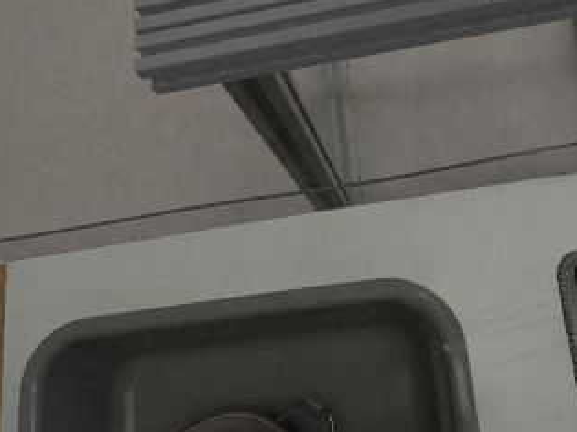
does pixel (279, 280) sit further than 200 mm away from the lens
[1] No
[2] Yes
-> 2
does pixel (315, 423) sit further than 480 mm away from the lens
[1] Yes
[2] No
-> 2
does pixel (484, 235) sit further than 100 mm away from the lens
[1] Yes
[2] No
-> 1
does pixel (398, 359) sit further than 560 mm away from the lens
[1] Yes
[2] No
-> 2
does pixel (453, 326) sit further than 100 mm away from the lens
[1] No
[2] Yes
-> 2
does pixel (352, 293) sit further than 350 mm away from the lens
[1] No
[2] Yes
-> 1
